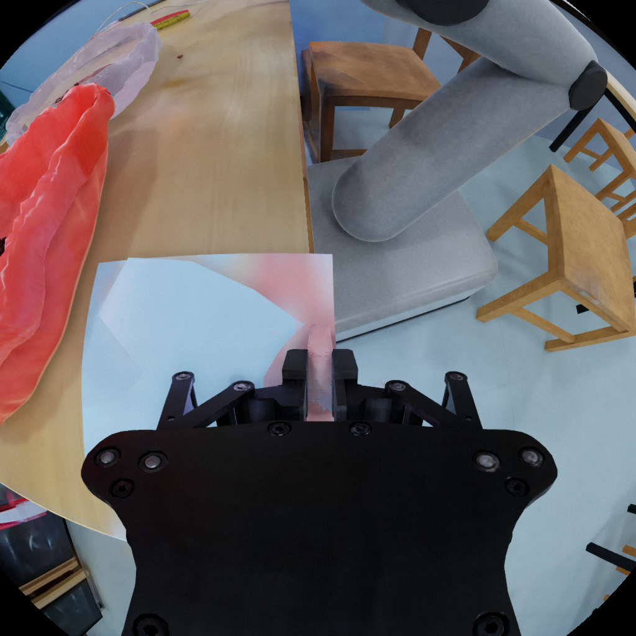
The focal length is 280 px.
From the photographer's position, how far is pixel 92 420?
4.01 inches

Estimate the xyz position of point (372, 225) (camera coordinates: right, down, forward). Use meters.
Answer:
(0.107, -0.179, 0.513)

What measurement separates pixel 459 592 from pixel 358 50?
1136 mm

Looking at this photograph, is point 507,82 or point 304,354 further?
point 507,82

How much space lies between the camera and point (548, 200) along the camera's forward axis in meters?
0.558

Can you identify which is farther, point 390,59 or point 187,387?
point 390,59

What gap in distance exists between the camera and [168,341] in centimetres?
10.9

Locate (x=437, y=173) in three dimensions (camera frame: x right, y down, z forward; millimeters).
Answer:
(201, -243, 395)

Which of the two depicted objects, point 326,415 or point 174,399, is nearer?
point 174,399

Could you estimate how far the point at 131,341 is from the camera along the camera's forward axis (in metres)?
0.110

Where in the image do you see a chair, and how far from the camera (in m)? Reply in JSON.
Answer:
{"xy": [571, 232], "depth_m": 0.474}

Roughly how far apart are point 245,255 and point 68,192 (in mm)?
100

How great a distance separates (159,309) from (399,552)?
0.124 metres

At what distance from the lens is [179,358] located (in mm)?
108

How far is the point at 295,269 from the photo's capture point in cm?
11.8

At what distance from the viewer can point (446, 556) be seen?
2.3 centimetres

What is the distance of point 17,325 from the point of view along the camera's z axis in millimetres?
71

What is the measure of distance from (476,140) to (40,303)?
1.736 ft
